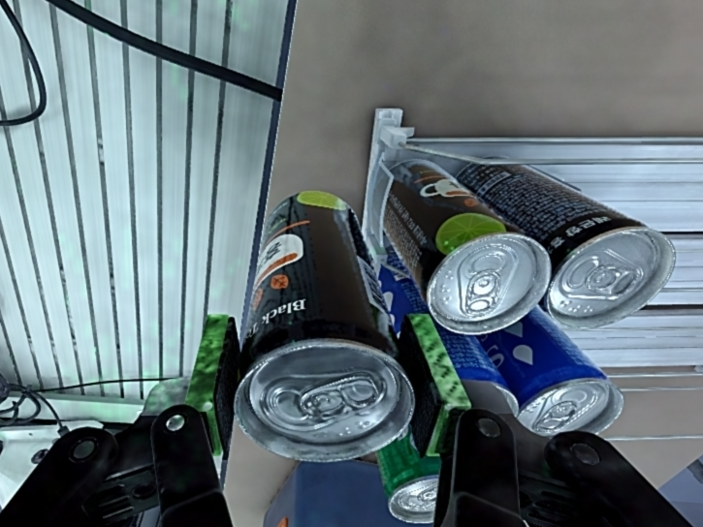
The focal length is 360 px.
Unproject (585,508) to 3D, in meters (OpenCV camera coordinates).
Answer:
(0.048, 0.052, 0.086)

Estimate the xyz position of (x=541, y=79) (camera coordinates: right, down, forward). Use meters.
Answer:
(0.116, -0.117, 0.257)

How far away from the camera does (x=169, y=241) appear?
406 mm

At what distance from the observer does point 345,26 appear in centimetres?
21.8

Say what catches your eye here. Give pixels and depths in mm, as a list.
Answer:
- black cable (246, 84): 305 mm
- black beverage can (318, 276): 116 mm

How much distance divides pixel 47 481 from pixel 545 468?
10.5 centimetres

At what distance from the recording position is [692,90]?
281mm

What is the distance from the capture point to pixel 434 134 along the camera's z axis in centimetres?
26.1

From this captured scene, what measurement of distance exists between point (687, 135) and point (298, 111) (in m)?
0.27

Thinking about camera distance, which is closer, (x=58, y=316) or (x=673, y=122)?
(x=673, y=122)

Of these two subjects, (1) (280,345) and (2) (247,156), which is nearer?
(1) (280,345)

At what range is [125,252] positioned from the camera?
0.40 metres

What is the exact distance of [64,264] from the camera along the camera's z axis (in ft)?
1.29

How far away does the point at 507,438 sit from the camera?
0.09 metres

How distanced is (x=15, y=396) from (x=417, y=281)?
625 millimetres

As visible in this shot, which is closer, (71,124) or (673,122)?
(673,122)

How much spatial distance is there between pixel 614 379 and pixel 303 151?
0.41 metres

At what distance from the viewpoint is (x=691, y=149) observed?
29.2 cm
